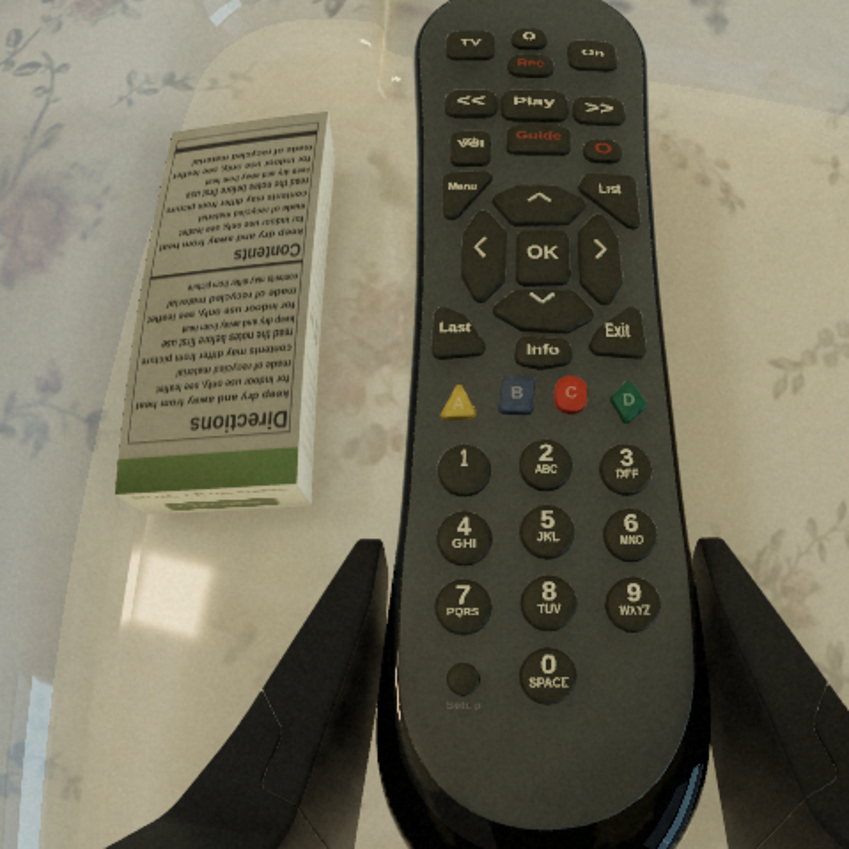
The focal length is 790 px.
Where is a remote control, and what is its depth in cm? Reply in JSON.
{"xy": [527, 686], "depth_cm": 11.0}
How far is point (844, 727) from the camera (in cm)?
9.4
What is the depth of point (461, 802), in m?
0.105
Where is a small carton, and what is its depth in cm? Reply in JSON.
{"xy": [217, 316], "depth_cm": 17.9}
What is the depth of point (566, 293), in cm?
13.4
